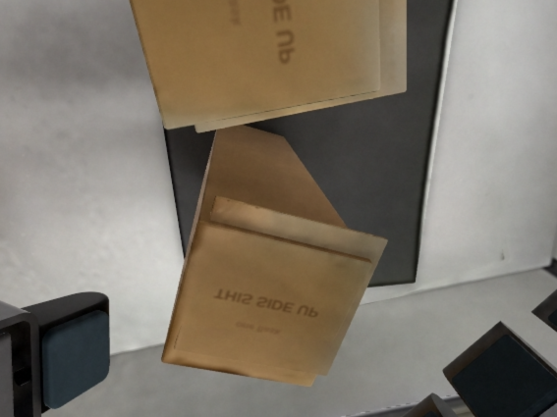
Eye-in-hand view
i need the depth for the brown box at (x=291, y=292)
0.122 m
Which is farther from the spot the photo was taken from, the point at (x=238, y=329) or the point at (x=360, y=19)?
the point at (x=238, y=329)
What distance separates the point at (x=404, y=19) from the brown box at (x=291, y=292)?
0.091 m
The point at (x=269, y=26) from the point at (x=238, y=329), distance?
0.101 m
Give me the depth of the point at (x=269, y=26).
0.086 m
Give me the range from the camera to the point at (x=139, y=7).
0.080 m
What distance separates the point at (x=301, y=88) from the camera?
0.093 m
